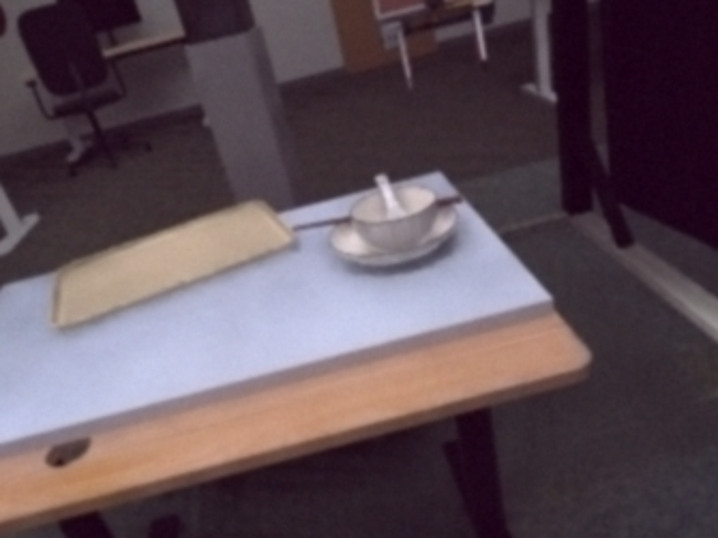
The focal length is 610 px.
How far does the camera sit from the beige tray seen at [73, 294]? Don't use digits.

Nine hundred seventy-two millimetres

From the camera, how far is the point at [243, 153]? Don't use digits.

One thousand three hundred sixty millimetres

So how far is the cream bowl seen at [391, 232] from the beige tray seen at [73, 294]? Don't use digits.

Five hundred forty millimetres

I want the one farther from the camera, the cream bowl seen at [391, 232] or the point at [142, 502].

The point at [142, 502]

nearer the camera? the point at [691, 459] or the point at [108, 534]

The point at [108, 534]

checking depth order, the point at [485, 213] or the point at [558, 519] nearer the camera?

The point at [558, 519]

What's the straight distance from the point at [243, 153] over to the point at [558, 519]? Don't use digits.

Nine hundred eighty-seven millimetres

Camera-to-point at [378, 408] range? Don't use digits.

Five hundred ninety-seven millimetres

